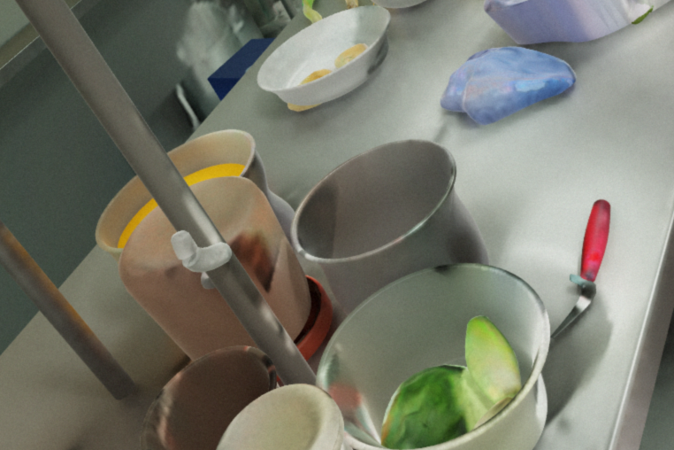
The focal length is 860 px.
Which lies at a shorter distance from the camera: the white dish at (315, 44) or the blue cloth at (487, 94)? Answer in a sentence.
Between the white dish at (315, 44) and the blue cloth at (487, 94), the one that comes first in depth is the blue cloth.
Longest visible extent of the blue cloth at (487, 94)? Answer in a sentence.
Taking its longest dimension, the blue cloth at (487, 94) measures about 0.141 meters.
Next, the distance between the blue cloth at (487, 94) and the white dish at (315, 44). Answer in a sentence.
The direct distance between the blue cloth at (487, 94) and the white dish at (315, 44) works out to 0.430 meters.
